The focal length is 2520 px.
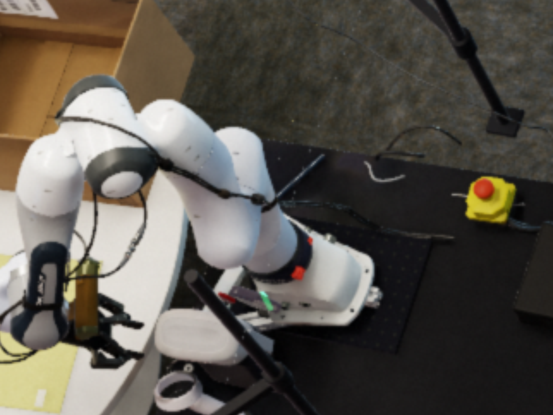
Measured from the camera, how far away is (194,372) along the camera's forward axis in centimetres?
463.4

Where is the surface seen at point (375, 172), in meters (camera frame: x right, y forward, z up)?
(0.184, 4.696, 0.065)

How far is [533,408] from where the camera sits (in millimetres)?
4380

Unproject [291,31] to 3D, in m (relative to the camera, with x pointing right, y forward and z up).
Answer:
(0.034, 5.915, 0.413)

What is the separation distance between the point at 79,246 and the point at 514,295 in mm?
947

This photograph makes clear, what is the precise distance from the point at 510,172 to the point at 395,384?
1179 millimetres

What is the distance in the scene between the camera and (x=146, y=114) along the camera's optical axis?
4080 mm

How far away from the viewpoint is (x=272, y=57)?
232.30 inches

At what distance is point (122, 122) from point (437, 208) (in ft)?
2.655

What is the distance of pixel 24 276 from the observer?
4301mm

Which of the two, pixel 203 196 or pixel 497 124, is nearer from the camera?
pixel 203 196

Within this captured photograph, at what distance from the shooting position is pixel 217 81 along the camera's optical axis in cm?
592.2

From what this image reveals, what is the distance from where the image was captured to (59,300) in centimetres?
422.4

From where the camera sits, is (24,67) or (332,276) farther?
(24,67)

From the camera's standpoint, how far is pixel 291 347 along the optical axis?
4.591m

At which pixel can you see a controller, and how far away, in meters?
[179,396], 4.515 meters

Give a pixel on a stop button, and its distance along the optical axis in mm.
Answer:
(485, 206), 4513 mm

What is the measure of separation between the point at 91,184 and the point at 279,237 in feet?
1.610

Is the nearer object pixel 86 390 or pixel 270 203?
pixel 270 203
